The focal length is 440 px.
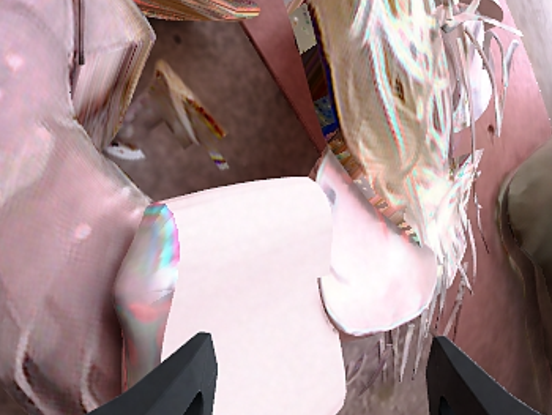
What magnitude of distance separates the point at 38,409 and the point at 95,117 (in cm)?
18.9

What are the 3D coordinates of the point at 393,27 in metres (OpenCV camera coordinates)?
(0.072, -0.111, 0.249)

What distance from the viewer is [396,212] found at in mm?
344

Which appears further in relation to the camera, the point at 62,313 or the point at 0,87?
the point at 62,313

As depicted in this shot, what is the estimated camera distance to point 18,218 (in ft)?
0.618

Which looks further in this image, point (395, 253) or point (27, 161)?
point (395, 253)

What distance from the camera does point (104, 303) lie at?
0.209 meters

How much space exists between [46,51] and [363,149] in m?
0.211

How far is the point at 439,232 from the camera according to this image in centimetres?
42.1

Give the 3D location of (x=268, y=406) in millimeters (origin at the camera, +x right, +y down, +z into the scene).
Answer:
(-6, 114, 236)

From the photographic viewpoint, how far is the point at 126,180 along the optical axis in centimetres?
29.5

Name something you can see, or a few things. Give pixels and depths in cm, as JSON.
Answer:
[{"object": "rounded block", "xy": [372, 253], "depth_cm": 35.0}]

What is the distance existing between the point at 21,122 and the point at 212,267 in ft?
0.373

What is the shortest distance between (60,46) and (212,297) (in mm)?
143

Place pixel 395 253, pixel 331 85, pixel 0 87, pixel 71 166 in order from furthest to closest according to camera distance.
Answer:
pixel 395 253, pixel 331 85, pixel 71 166, pixel 0 87

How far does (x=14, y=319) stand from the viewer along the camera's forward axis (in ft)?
0.653

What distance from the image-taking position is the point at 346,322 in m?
0.302

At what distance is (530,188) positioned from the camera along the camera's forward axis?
1.849ft
